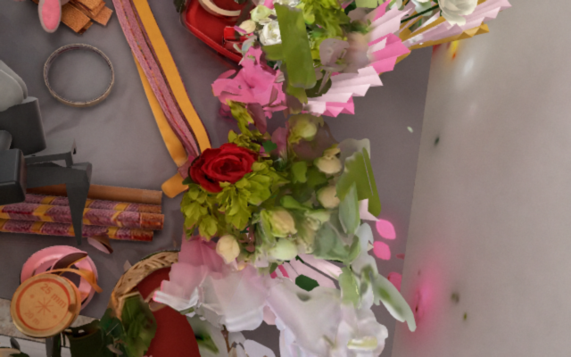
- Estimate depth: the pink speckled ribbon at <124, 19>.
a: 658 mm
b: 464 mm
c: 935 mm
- a
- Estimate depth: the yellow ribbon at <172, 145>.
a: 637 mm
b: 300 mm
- a
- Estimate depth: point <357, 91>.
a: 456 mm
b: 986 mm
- a
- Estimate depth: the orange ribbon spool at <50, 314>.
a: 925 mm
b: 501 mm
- b
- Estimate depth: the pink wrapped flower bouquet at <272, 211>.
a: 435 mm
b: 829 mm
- a
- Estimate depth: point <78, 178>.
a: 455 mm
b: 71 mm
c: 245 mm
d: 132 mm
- a
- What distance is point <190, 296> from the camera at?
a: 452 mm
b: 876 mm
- a
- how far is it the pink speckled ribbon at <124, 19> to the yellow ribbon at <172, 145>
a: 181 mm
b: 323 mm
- a
